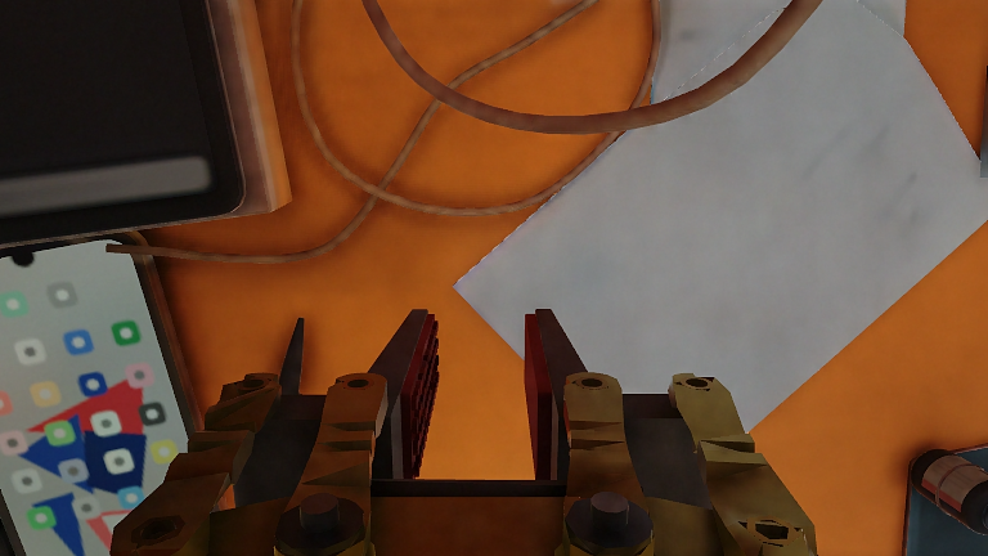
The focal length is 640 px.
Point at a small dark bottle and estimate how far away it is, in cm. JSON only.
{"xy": [946, 474], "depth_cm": 30.0}
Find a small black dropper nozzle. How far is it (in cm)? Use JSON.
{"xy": [293, 352], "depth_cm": 26.0}
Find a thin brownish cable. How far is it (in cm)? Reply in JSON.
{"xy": [444, 209], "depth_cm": 25.6}
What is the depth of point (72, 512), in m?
0.26
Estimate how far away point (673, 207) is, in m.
0.27
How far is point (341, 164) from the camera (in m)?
0.25
